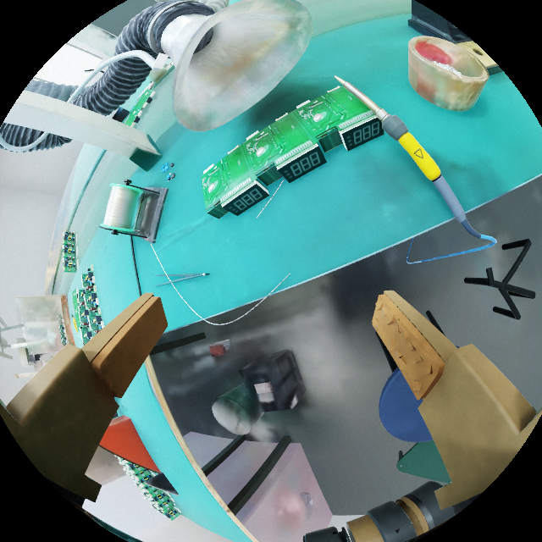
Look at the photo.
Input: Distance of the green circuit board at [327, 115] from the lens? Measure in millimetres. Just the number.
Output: 164
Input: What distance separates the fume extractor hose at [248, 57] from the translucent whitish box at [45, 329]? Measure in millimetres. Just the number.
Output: 1822
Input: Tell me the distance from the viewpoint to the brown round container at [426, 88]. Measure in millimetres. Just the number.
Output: 117
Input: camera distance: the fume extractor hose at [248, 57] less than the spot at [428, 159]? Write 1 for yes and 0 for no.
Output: 0
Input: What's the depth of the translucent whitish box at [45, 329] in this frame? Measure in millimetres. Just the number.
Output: 828
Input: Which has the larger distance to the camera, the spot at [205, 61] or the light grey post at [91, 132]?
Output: light grey post at [91, 132]
